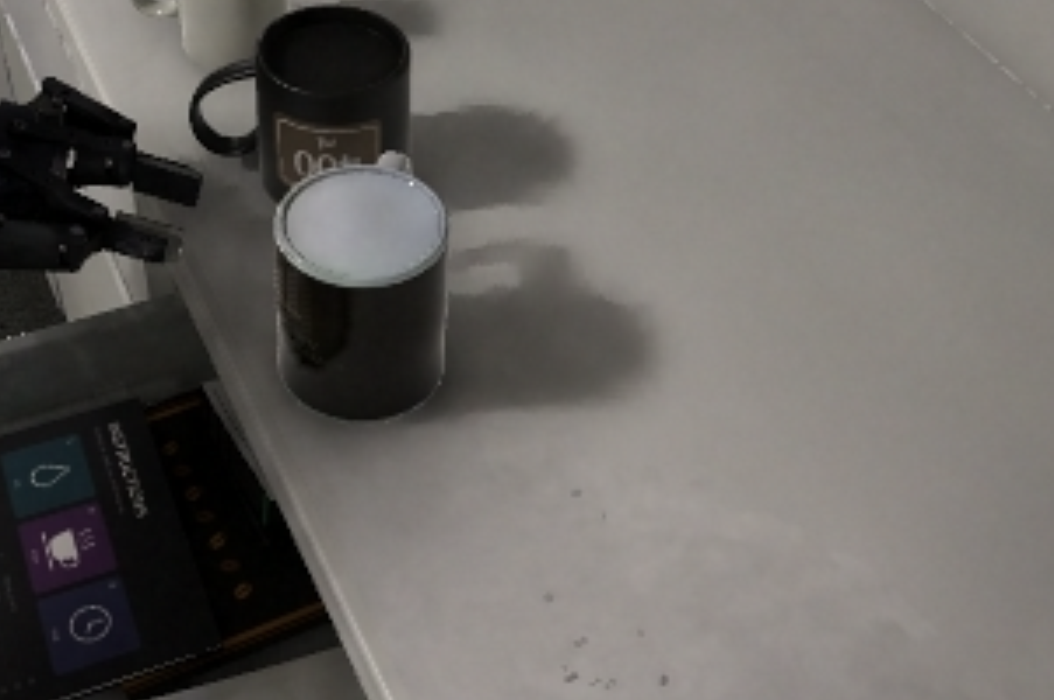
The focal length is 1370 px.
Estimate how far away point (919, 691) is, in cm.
62.4
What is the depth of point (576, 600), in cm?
64.5
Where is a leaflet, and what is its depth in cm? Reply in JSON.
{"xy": [267, 610], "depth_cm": 85.2}
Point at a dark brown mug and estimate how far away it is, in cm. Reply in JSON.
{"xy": [372, 327], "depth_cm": 65.4}
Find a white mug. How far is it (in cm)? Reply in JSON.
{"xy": [225, 33], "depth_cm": 86.7}
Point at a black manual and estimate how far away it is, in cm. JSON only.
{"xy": [47, 603], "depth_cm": 84.2}
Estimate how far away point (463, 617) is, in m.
0.635
